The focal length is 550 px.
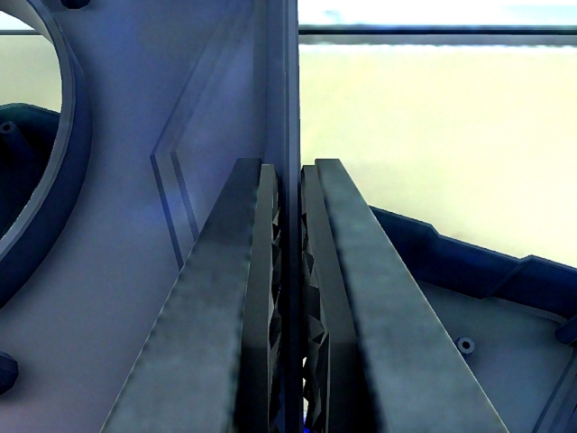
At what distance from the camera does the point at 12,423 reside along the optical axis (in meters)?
0.096

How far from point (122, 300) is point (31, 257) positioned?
0.019m

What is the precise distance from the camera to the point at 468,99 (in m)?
0.285

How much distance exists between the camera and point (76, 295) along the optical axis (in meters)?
0.106

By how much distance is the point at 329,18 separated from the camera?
31.3cm

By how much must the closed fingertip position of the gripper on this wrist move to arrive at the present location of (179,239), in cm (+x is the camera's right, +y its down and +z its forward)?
(-2.2, 0.3, 1.7)

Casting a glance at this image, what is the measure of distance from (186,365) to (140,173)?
8.7 cm

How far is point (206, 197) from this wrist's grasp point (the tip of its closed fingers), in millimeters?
26

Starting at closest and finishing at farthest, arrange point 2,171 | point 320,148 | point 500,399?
point 500,399
point 2,171
point 320,148

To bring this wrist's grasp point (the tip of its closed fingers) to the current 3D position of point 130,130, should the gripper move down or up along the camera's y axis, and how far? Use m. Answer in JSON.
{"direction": "up", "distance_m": 0.021}

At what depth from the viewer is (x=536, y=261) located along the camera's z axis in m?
0.201

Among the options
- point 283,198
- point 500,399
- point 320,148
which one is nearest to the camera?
point 283,198

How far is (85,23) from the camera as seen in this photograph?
0.134 meters

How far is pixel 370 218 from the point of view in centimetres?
6.3

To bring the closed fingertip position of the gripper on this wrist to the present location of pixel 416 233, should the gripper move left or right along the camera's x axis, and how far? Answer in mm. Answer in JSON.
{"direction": "right", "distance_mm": 49}

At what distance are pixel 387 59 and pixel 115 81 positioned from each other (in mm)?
202

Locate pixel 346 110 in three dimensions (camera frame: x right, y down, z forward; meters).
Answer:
(0.029, -0.054, 0.279)

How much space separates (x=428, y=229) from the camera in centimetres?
20.6

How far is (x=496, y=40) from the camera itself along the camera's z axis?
30.7 centimetres

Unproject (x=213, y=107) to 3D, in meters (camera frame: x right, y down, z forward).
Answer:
(-0.017, -0.024, 0.121)

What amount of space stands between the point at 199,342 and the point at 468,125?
0.862 ft

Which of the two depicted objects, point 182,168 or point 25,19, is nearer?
point 182,168

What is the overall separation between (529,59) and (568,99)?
0.032m

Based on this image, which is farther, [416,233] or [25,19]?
[416,233]

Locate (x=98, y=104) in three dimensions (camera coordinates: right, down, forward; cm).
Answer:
(-4.3, -2.5, 12.4)

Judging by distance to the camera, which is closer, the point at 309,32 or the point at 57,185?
the point at 57,185

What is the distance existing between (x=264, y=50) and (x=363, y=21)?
0.683 feet
